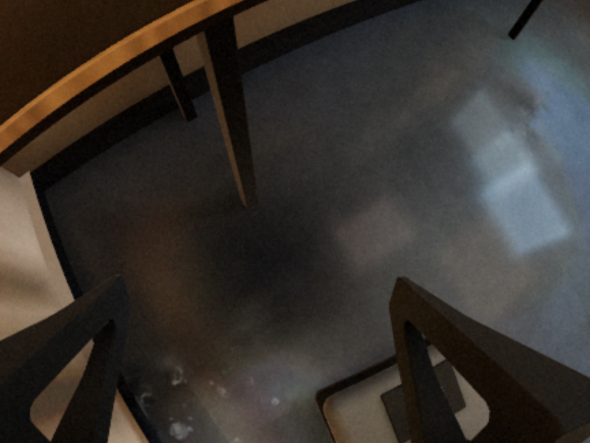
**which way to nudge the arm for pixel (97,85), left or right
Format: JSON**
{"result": "left"}

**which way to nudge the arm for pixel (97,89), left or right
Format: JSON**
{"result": "left"}

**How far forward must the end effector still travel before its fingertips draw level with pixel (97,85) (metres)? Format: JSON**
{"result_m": 0.042}

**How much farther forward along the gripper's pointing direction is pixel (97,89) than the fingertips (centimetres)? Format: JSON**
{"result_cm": 4.3}

